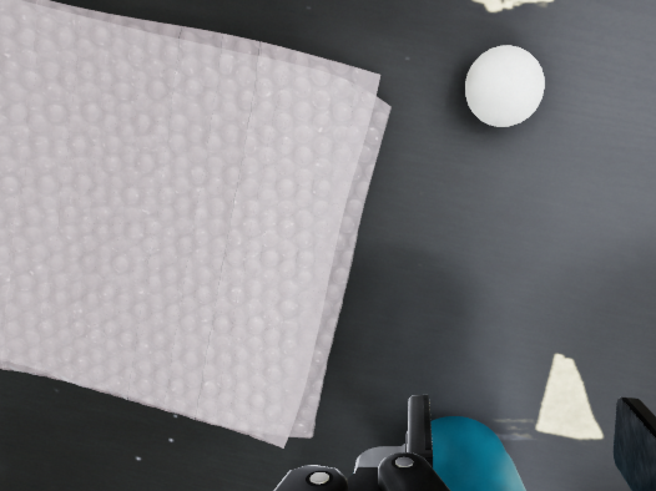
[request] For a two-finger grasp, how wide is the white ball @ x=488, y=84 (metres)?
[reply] Looks like 0.037 metres.
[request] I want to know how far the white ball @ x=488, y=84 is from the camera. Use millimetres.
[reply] Around 238 millimetres.
